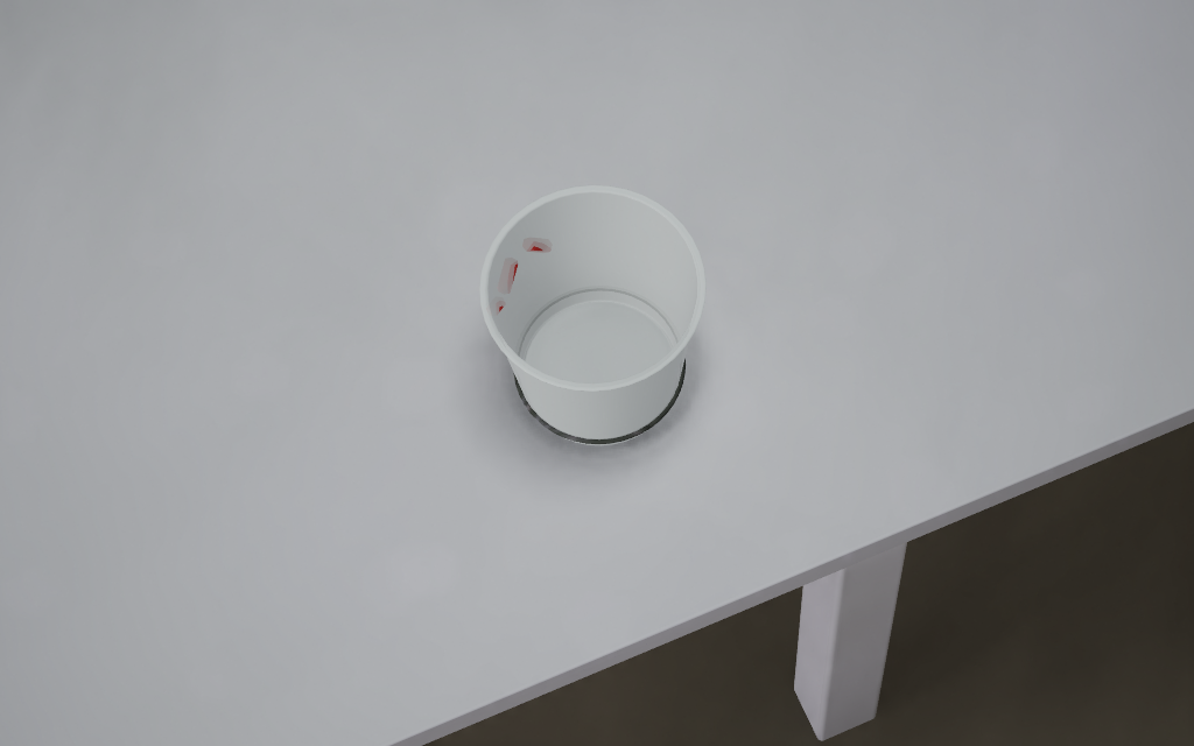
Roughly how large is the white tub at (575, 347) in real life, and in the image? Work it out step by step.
True span: about 11.4 cm
Edge pixels: (506, 356), (702, 263)
Apparent span = sqrt((702 - 506)^2 + (356 - 263)^2) = 217 px
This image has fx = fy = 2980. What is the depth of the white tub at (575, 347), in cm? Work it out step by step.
Distance from the camera = focal length * true span / apparent span = 2980 * 11.4 / 217 = 156.6 cm
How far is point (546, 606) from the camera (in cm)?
160.2
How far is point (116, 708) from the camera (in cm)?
158.8
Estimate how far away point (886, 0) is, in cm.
174.0
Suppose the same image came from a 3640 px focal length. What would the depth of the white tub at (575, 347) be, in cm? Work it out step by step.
Distance from the camera = focal length * true span / apparent span = 3640 * 11.4 / 217 = 191.2 cm
